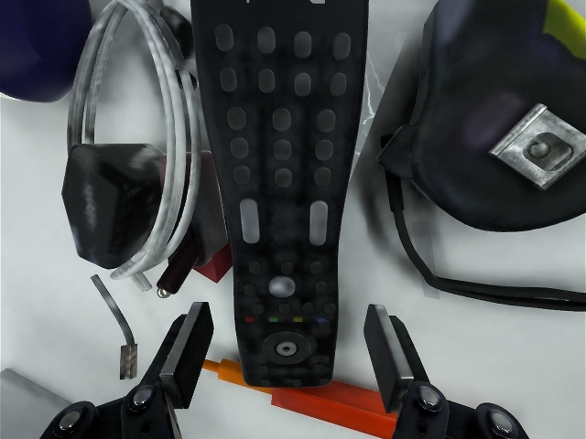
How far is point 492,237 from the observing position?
0.127m

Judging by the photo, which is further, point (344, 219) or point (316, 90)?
point (344, 219)

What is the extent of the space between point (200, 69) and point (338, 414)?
0.187 meters

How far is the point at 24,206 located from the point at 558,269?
330 millimetres

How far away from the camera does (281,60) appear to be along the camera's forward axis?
0.245ft

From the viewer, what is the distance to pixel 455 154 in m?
0.093

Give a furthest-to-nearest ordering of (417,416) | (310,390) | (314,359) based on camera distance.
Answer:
(310,390) > (314,359) > (417,416)

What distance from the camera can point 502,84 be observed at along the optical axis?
0.084m

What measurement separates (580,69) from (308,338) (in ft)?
0.460

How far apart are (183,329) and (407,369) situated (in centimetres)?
8.7

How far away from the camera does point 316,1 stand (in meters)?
0.069

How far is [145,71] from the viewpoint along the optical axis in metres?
0.142

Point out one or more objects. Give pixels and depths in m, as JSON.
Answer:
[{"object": "black remote control", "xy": [265, 158], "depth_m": 0.088}, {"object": "bundled cord", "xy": [128, 212], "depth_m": 0.114}]

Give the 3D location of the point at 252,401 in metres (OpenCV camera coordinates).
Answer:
(-0.030, 0.134, 0.192)

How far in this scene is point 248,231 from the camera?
0.099 meters

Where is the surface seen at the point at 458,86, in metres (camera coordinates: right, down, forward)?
(0.055, -0.045, 0.087)

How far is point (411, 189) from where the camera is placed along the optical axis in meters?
0.129
